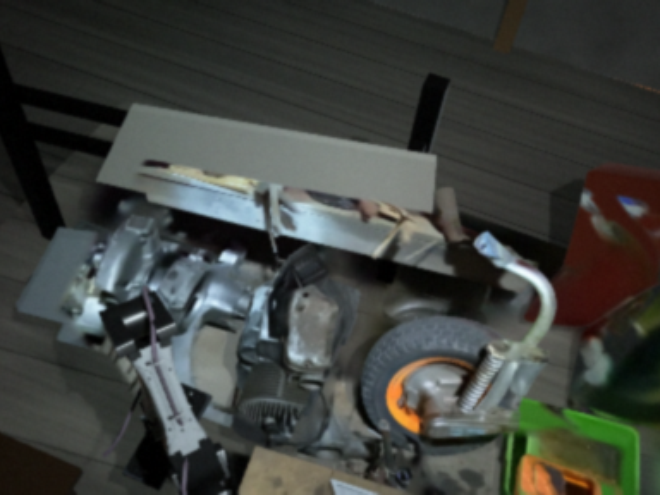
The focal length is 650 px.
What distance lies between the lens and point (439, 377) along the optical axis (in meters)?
1.447

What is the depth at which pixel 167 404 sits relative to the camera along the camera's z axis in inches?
39.09

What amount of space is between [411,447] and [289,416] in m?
0.343

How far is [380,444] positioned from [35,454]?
74.9cm

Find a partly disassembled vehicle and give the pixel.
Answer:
[439, 361]

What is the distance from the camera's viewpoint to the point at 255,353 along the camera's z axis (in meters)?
1.465

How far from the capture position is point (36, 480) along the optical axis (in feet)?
4.323

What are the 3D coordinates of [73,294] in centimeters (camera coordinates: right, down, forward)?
(-60.7, 11.2, 157.0)

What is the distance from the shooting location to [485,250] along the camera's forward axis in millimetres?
1292

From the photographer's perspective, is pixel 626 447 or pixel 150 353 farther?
pixel 626 447

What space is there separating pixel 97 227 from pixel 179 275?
14.47 inches

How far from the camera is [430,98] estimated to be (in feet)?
4.484

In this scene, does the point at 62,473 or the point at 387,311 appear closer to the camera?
the point at 62,473

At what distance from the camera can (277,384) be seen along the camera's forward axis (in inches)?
55.75

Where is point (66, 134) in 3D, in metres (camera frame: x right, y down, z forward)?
(-0.606, -0.259, 1.527)

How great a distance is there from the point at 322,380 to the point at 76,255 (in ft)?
2.301

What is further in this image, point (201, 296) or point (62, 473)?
point (201, 296)

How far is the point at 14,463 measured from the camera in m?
1.335
